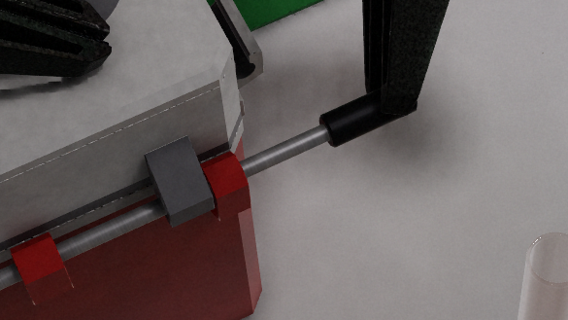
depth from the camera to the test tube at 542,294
444 millimeters
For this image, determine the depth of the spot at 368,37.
518 millimeters
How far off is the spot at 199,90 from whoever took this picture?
462 millimeters
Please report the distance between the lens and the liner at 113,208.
499 millimeters
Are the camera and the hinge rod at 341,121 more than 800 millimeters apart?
nope
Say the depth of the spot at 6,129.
453 millimeters
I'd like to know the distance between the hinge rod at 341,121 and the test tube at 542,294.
95 millimeters
